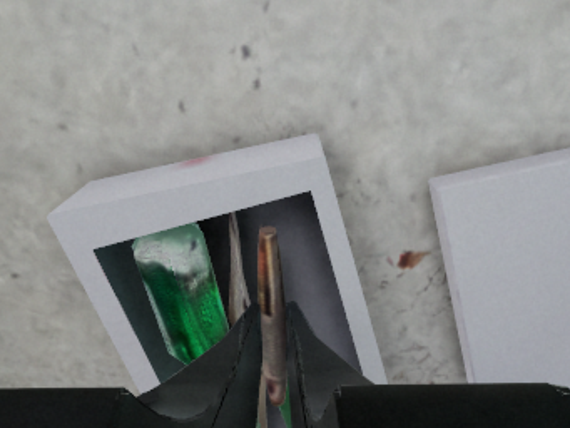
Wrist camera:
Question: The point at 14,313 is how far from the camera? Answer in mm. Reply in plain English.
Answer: Depth: 202 millimetres.

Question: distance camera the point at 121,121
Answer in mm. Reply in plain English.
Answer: I'd say 168 millimetres.

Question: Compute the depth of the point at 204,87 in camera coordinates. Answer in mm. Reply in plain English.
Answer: I'd estimate 163 millimetres.

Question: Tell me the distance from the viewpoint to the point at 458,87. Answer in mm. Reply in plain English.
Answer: It's 163 millimetres away.

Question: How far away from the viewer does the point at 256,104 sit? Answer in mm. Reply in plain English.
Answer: The point at 256,104 sits about 165 millimetres away.

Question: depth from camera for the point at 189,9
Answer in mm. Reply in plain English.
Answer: About 152 millimetres.

